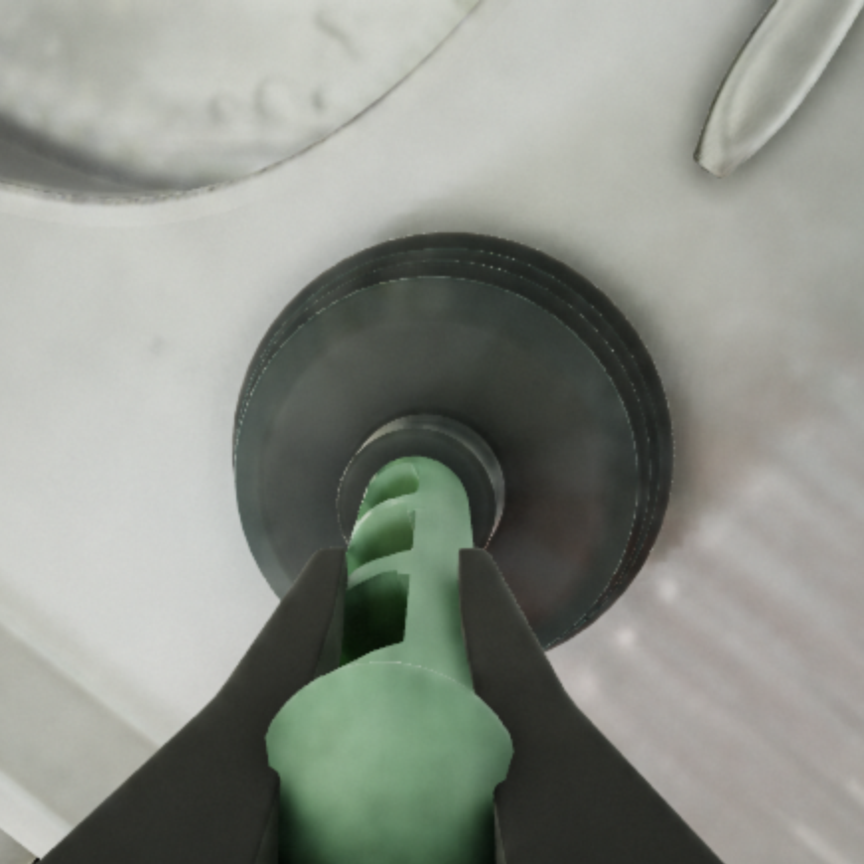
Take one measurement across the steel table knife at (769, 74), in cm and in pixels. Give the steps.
Physical size ≈ 1.7 cm
Opposite edges: (737, 53), (804, 98)
Apparent size = sqrt((804 - 737)^2 + (98 - 53)^2) = 81 px
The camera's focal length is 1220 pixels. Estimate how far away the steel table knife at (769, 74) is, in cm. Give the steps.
Distance = focal length * physical size / apparent size = 1220 * 1.7 / 81 = 25.6 cm
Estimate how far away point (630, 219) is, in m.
0.26
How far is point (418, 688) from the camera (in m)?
0.09
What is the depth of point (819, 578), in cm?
26.9
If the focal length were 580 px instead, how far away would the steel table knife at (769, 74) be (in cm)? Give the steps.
Distance = focal length * physical size / apparent size = 580 * 1.7 / 81 = 12.2 cm
